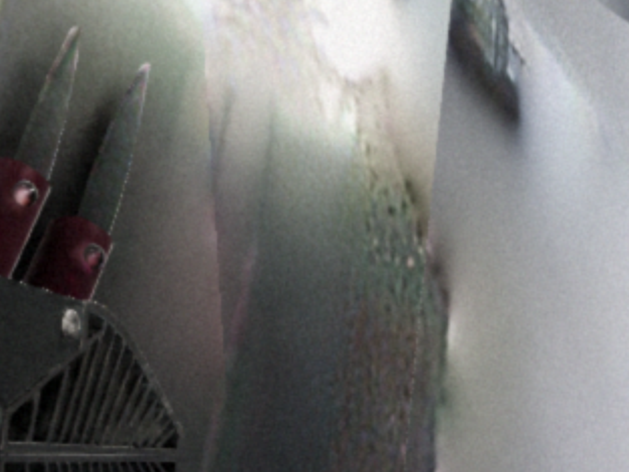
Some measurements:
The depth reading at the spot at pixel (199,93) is 26.1 centimeters.
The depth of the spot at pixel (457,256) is 37.0 centimeters.
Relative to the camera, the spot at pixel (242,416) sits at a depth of 25.8 centimeters.
